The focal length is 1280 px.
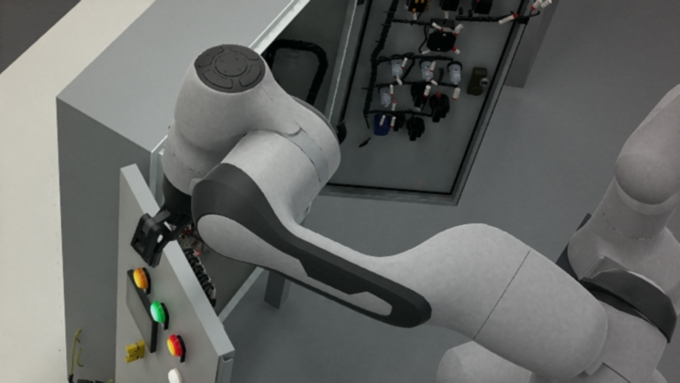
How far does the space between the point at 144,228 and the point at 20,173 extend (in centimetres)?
128.7

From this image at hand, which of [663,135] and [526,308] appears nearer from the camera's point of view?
[526,308]

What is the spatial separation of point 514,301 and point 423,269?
9.3cm

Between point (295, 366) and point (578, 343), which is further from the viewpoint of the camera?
point (295, 366)

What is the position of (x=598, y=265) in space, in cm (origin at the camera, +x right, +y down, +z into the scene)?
(43.2, 12.3, 213.8)

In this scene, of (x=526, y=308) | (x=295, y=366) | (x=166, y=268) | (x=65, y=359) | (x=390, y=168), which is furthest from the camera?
(x=295, y=366)

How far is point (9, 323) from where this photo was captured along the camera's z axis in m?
2.427

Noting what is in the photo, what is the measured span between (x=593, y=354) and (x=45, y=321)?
1445mm

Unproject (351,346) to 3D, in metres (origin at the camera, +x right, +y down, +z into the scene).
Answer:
(0.030, 0.420, 3.476)

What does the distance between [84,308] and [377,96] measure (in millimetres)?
714

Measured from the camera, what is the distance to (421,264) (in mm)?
1236

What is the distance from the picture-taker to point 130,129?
1.715 meters

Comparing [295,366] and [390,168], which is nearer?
[390,168]

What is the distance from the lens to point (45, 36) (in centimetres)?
286.1

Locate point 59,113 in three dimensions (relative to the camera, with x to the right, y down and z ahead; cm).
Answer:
(-38.4, -10.7, 175.3)

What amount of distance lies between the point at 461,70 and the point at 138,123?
0.867 meters

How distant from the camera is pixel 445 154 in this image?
2.625 meters

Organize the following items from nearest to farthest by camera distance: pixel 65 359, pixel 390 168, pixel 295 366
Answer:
pixel 65 359 → pixel 390 168 → pixel 295 366

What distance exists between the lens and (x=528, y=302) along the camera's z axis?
123.0 centimetres

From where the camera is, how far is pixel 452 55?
7.819ft

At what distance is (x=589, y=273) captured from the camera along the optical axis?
2157mm

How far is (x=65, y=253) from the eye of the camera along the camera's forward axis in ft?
6.653

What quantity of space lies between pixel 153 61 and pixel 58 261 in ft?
2.790
